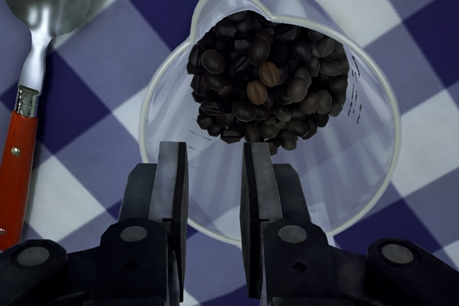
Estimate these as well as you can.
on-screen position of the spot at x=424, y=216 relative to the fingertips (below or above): below
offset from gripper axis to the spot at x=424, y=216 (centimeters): right 10.8, down 8.9
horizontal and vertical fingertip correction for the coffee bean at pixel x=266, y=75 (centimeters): right 2.1, up 0.0
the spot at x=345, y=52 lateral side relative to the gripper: right
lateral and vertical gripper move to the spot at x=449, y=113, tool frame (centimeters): right 11.0, down 3.2
